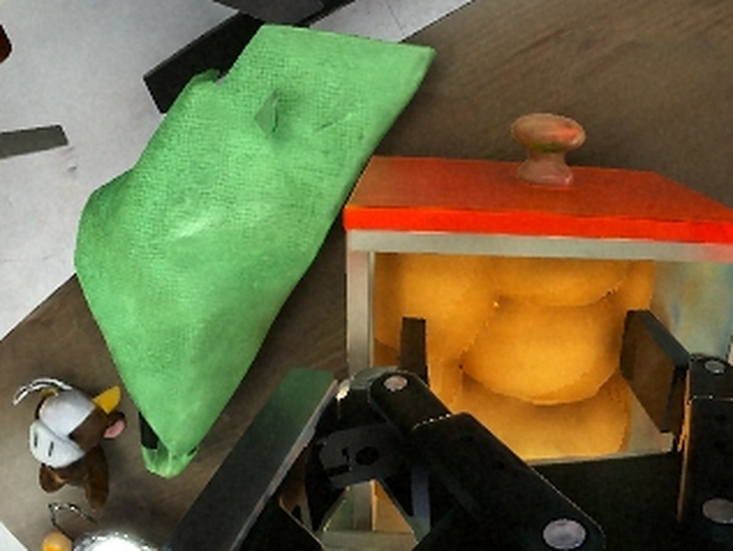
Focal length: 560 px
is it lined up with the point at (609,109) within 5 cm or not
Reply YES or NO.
NO

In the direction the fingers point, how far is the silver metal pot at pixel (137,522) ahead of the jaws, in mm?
55 mm

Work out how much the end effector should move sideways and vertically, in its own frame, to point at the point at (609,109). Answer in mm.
right: 47 mm / up: 67 mm

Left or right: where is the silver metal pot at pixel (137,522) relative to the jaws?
left

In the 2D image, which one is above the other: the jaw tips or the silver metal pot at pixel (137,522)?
the jaw tips

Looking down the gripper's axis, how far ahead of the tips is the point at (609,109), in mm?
68 mm

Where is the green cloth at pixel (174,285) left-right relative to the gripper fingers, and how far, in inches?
left: 5.1 in

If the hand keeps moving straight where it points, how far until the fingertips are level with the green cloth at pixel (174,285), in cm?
4.1 cm

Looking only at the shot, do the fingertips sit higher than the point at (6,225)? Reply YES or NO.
NO

